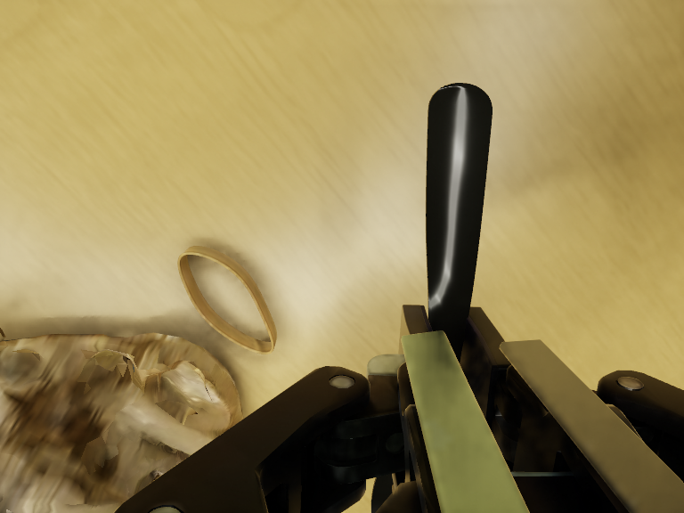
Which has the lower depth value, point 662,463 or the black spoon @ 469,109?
point 662,463
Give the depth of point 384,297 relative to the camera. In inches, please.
10.0
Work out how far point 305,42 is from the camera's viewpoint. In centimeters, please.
22.3
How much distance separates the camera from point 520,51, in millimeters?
226
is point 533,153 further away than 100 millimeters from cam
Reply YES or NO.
YES
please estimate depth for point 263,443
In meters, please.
0.098
